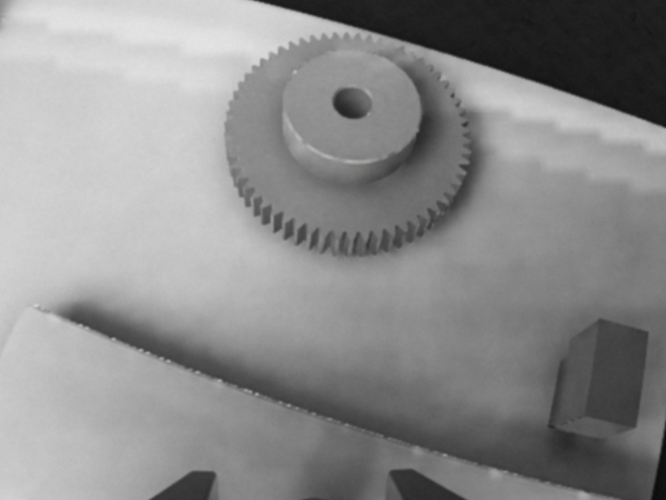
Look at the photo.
[request] What's the minimum gripper opening that fits around the large grey gear at [295, 151]?
[reply] 6.2 centimeters
[request] Report the depth value at the grey block plug.
[reply] 11.4 centimeters
[request] What depth does the camera see the large grey gear at [295, 151] at?
[reply] 15.7 centimeters
